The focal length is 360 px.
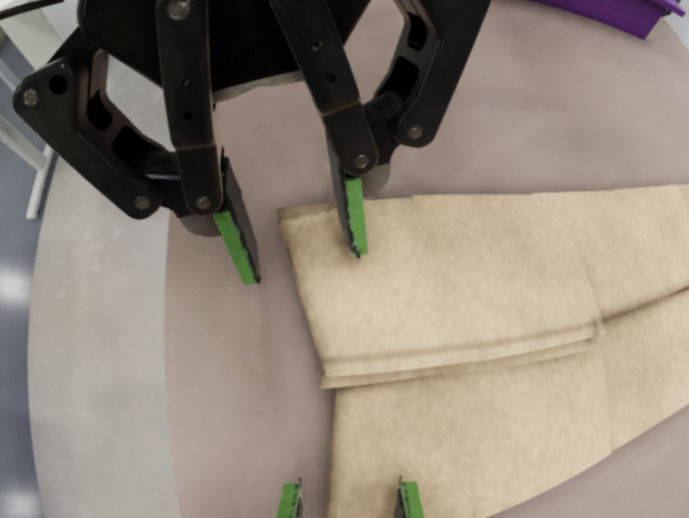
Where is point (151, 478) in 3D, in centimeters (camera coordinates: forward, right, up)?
(85.2, -60.2, -69.1)

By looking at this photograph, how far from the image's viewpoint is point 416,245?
150 millimetres

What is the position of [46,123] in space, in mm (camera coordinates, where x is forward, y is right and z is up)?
(67, -80, 36)

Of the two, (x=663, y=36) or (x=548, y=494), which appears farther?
(x=663, y=36)

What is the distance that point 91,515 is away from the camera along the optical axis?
30.88 inches

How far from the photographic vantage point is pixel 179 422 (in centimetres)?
14.6

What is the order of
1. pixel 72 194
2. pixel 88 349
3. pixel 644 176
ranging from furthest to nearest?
pixel 72 194 → pixel 88 349 → pixel 644 176

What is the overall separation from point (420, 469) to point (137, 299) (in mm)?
1142

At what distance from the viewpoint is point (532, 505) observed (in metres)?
0.134

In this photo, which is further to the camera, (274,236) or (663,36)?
(663,36)

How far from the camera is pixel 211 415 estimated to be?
148mm

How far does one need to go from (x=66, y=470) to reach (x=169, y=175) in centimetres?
141.7

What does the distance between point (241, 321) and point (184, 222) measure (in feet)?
0.215

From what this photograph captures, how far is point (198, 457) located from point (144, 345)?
1024 millimetres

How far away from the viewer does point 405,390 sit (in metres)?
0.130

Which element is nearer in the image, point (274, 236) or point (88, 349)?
point (274, 236)

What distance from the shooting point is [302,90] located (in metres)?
0.202

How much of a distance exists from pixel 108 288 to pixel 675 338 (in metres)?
1.340

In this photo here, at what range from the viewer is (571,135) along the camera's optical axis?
0.650 feet

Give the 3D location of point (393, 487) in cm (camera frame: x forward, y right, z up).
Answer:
(12.2, 2.0, -9.2)

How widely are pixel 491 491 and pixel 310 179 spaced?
0.174 m

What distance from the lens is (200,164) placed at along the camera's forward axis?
92mm

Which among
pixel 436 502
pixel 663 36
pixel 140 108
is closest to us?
pixel 436 502
